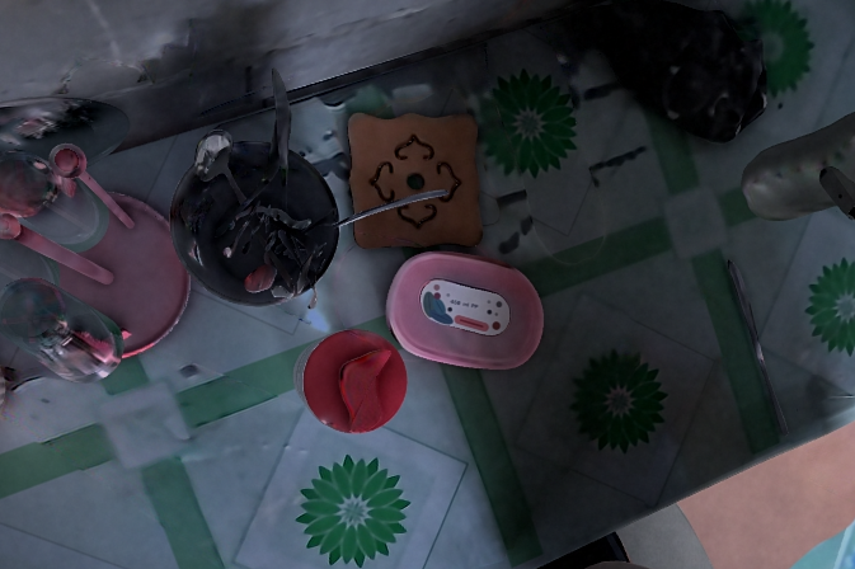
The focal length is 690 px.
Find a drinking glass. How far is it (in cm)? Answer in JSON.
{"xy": [36, 329], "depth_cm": 52.7}
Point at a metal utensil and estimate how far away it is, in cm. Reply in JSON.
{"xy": [745, 302], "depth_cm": 83.4}
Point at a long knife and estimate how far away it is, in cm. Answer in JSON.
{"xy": [282, 128], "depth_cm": 56.4}
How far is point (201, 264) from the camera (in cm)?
63.3
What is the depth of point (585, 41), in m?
0.790
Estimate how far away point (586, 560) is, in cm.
121.7
